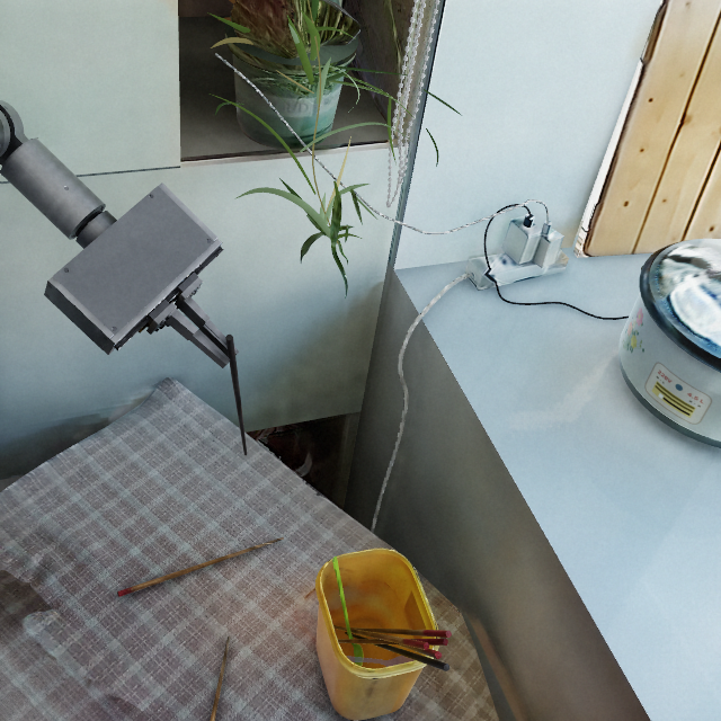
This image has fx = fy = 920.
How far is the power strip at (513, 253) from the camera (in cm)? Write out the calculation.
Physical span ≈ 8.4 cm
Edge pixels: (508, 227), (520, 281)
Apparent span = sqrt((520 - 508)^2 + (281 - 227)^2) = 55 px
Distance from the camera = focal length * physical span / apparent span = 920 * 8.4 / 55 = 140.5 cm
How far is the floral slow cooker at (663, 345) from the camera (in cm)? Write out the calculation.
Physical span ≈ 22.4 cm
Edge pixels: (640, 272), (695, 440)
Apparent span = sqrt((695 - 640)^2 + (440 - 272)^2) = 177 px
Distance from the camera = focal length * physical span / apparent span = 920 * 22.4 / 177 = 116.4 cm
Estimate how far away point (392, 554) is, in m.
1.073
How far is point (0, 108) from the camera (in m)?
0.852
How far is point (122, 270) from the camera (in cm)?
86.2
